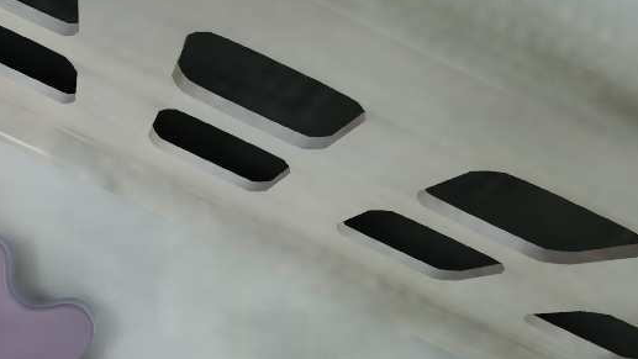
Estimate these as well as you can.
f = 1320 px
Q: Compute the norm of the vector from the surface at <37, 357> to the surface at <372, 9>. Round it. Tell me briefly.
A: approx 10 cm
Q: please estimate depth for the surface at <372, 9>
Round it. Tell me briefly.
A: The surface at <372, 9> sits about 8 cm away.
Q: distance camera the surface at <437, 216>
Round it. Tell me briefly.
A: The depth is 13 cm.
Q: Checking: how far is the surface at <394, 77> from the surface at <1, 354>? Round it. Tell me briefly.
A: It's about 10 cm.
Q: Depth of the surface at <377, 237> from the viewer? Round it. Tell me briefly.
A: Close to 19 cm.
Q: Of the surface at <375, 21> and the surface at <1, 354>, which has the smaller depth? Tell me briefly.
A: The surface at <375, 21> is in front.
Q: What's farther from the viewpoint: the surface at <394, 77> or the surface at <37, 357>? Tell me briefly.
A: My answer is the surface at <37, 357>.
